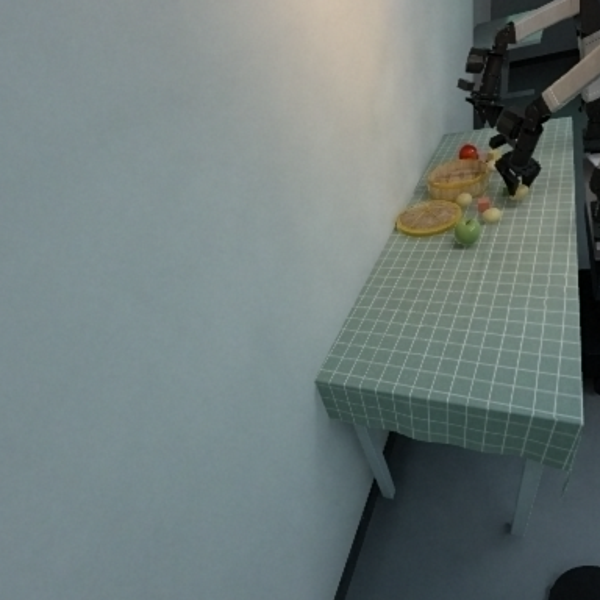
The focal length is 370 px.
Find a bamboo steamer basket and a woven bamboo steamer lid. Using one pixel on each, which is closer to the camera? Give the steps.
Bamboo steamer basket: at (446, 174), depth ≈ 143.7 cm
Woven bamboo steamer lid: at (449, 214), depth ≈ 121.8 cm
Depths: 121.8 < 143.7
Answer: woven bamboo steamer lid
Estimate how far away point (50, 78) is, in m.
0.351
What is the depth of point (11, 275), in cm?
33.9
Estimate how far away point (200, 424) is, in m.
0.568
